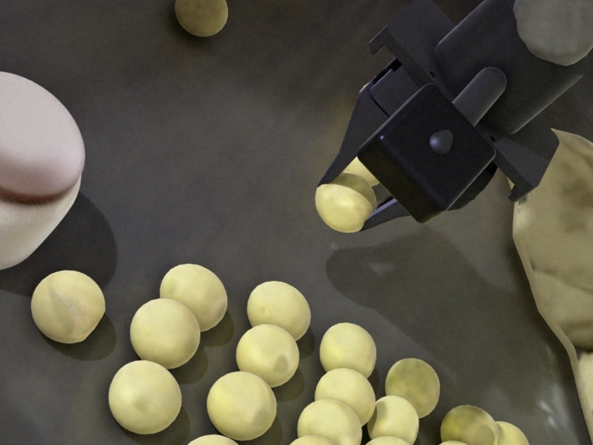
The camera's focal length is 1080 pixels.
Could you check which is nearer to the camera, the surface at (466, 342) or the yellow dough ball at pixel (351, 209)?
Answer:
yellow dough ball at pixel (351, 209)
Could you check which is nearer to the camera, the surface at (202, 381) or the surface at (426, 300)?
Answer:
surface at (202, 381)
Could you check which is nearer to the camera, the surface at (81, 237) or the surface at (11, 204)?
Answer:
surface at (11, 204)
distance from camera to the surface at (157, 68), in inches?
Answer:
24.4
How much distance separates the camera from the surface at (402, 371), in inches?
Answer:
23.1
